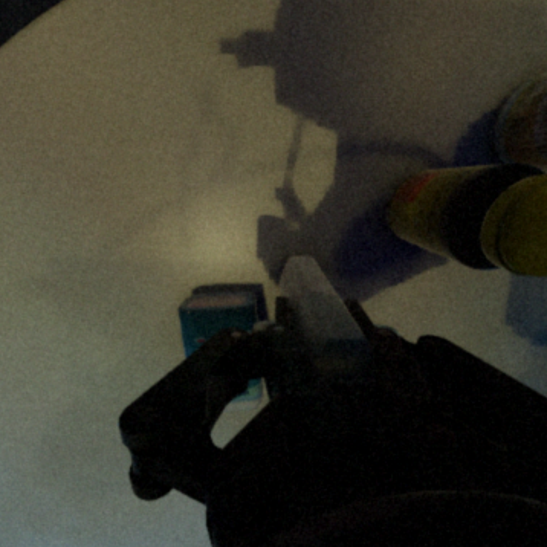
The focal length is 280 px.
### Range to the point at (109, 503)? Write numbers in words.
thirty centimetres

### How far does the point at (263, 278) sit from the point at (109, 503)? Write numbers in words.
thirty-three centimetres

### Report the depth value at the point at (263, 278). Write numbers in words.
twenty-three centimetres

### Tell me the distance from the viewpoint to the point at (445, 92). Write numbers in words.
nineteen centimetres

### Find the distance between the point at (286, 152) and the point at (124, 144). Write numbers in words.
eleven centimetres

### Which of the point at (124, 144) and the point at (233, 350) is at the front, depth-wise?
the point at (233, 350)

